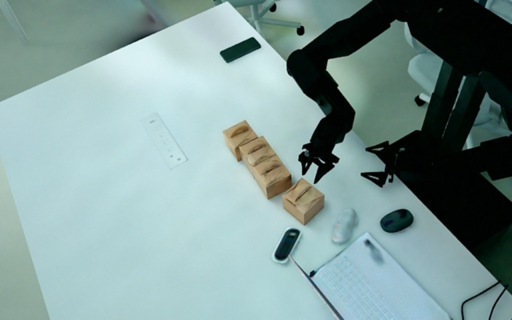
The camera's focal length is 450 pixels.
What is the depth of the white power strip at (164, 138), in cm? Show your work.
Physical size: about 7.9 cm
Opposite edges: (154, 145), (172, 134)
Size in the image = sqrt((172 - 154)^2 + (145 - 134)^2) = 21 px
Distance = focal length * physical size / size in the image = 450 * 7.9 / 21 = 169.3 cm
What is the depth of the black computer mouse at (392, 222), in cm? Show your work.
Physical size: about 10.4 cm
Opposite edges: (382, 228), (411, 213)
Size in the image = sqrt((411 - 382)^2 + (228 - 213)^2) = 33 px
Distance = focal length * physical size / size in the image = 450 * 10.4 / 33 = 141.8 cm
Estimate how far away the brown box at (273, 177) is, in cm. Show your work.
Physical size: about 12.3 cm
Opposite edges: (264, 160), (281, 192)
Size in the image = sqrt((281 - 264)^2 + (192 - 160)^2) = 36 px
Distance = focal length * physical size / size in the image = 450 * 12.3 / 36 = 153.8 cm
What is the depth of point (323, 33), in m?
1.418
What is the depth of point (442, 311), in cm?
123.9
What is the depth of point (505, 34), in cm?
108.8
